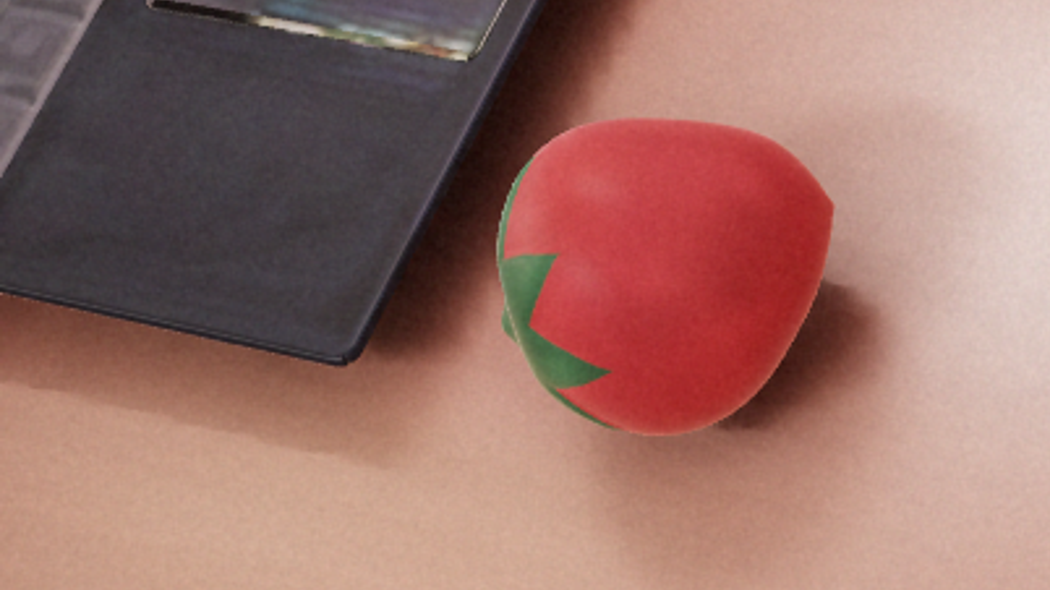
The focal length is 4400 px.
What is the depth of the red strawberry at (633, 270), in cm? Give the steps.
Real size ≈ 5.2 cm
Opposite edges: (496, 248), (812, 300)
Apparent size = √((812 - 496)² + (300 - 248)²) = 320 px
Distance = focal length × real size / apparent size = 4400 × 5.2 / 320 = 71.5 cm
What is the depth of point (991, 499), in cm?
70.8
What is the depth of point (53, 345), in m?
0.803
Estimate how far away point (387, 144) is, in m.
0.773
